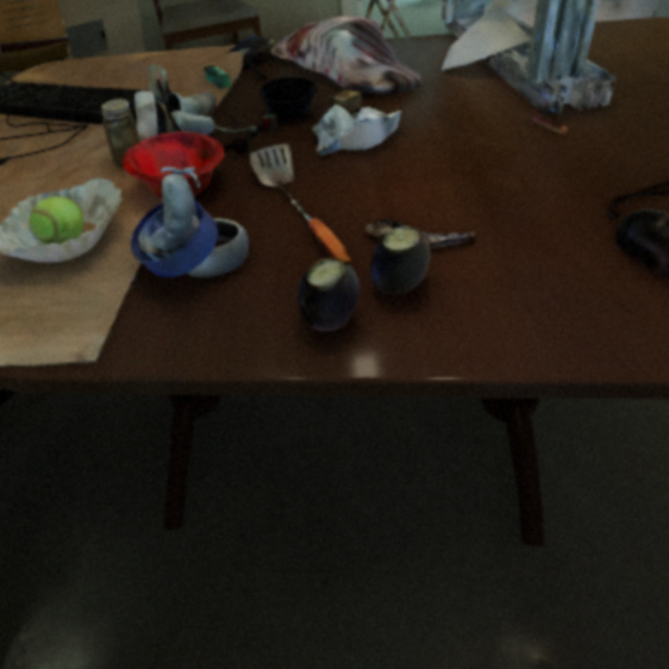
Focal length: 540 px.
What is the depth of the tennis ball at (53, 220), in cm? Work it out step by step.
Physical size ≈ 6.1 cm
Edges: (31, 228), (80, 212)
Size in pixels = √((80 − 31)² + (228 − 212)²) = 52 px
Depth = focal length × physical size / size in pixels = 540 × 6.1 / 52 = 63.3 cm
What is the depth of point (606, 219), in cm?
63.3
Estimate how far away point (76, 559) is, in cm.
117.1
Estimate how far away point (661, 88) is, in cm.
87.3
